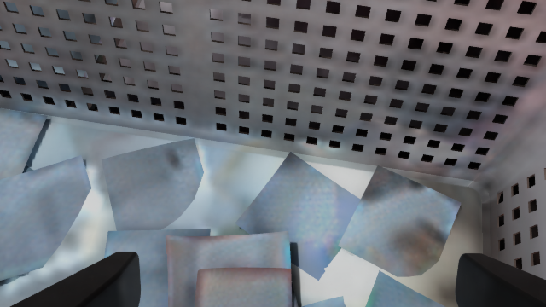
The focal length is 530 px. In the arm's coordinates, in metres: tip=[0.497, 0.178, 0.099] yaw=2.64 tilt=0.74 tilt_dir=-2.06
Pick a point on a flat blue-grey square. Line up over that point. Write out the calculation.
Flat blue-grey square: at (299, 202)
Where the gripper would land: below the image
Offset right in the image ~ 0.012 m
Offset up in the image ~ 0.072 m
Image right, in the arm's axes = (cos(yaw), sin(yaw)) = (cos(2.64), sin(2.64)) = (-0.877, 0.481)
Image up, in the arm's axes = (-sin(yaw), cos(yaw)) = (-0.481, -0.877)
Move = offset right * image right + offset up * image up = 0.012 * (-0.877, 0.481) + 0.072 * (-0.481, -0.877) = (-0.045, -0.057) m
New position = tip + move = (0.497, 0.178) + (-0.045, -0.057) = (0.452, 0.121) m
Length of the move = sqrt((-0.045)**2 + (-0.057)**2) = 0.073 m
Lined up before moving (within 0.02 m)? 0.073 >= 0.02, so no
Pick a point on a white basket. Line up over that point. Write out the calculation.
White basket: at (218, 207)
Where the gripper would land: below the image
Offset right in the image ~ -0.031 m
Offset up in the image ~ 0.071 m
Image right, in the arm's axes = (cos(yaw), sin(yaw)) = (cos(2.64), sin(2.64)) = (-0.877, 0.481)
Image up, in the arm's axes = (-sin(yaw), cos(yaw)) = (-0.481, -0.877)
Move = offset right * image right + offset up * image up = -0.031 * (-0.877, 0.481) + 0.071 * (-0.481, -0.877) = (-0.007, -0.077) m
New position = tip + move = (0.497, 0.178) + (-0.007, -0.077) = (0.490, 0.101) m
Length of the move = sqrt((-0.007)**2 + (-0.077)**2) = 0.077 m
Lined up before moving (within 0.02 m)? 0.077 >= 0.02, so no
